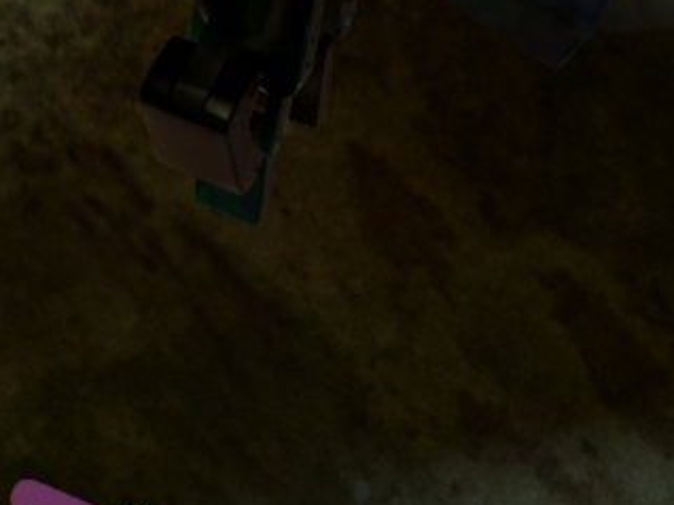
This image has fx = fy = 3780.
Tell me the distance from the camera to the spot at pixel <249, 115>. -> 103.8 cm
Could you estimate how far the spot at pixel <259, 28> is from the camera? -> 102.8 cm
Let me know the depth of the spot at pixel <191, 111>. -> 102.4 cm
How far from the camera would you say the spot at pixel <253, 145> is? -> 105.8 cm
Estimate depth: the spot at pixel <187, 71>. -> 102.6 cm
